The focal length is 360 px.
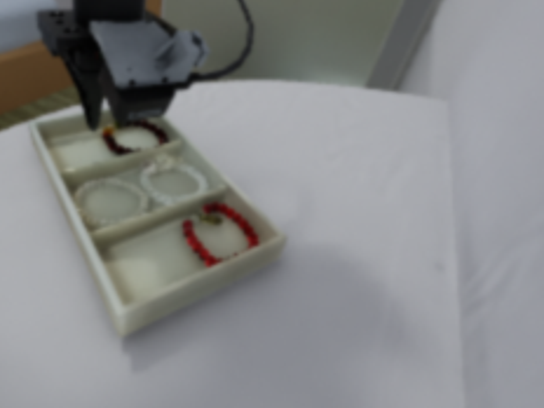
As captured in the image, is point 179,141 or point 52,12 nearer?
point 52,12

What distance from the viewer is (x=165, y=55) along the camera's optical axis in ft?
0.73

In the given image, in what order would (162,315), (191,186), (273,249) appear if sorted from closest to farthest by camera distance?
(162,315)
(273,249)
(191,186)

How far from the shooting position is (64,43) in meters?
0.21

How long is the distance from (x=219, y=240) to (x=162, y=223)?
0.05m

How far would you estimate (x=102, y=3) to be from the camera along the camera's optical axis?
0.718ft

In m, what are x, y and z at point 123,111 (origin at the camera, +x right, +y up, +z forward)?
(-0.101, 0.059, 0.212)

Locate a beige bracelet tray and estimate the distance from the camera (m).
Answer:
[134, 273], 0.244 m

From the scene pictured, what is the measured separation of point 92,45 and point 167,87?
67 millimetres

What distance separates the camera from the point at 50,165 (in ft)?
0.86

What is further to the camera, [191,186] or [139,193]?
[191,186]

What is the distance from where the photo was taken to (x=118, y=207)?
281mm

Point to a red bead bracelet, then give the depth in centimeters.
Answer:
(205, 254), 26.6 centimeters

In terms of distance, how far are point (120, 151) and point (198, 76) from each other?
4.89 inches

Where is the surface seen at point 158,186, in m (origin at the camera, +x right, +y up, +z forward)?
(-0.111, 0.015, 0.314)

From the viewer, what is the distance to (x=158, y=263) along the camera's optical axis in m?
0.26

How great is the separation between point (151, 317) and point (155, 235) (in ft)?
0.23

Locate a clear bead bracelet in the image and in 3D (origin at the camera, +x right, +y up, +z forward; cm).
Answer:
(174, 160), at (-10.3, 4.2, 33.9)

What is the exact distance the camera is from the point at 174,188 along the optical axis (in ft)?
1.04

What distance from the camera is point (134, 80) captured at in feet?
0.68
